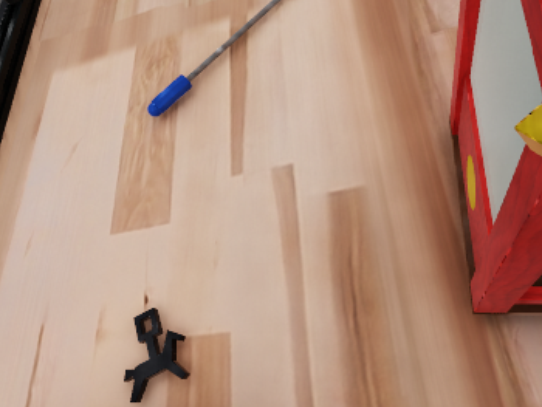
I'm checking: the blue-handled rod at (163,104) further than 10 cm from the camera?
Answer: Yep.
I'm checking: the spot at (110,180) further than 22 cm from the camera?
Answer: Yep.
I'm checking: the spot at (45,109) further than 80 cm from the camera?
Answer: Nope.
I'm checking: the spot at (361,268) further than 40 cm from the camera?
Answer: Nope.
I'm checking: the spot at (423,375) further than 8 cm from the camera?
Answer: Yep.
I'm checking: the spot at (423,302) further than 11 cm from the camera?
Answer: Yep.
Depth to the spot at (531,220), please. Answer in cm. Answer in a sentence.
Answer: The depth at the spot at (531,220) is 9.2 cm.
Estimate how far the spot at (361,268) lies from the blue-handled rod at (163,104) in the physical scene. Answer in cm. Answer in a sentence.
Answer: The real-world distance between the blue-handled rod at (163,104) and the spot at (361,268) is approximately 19.3 cm.
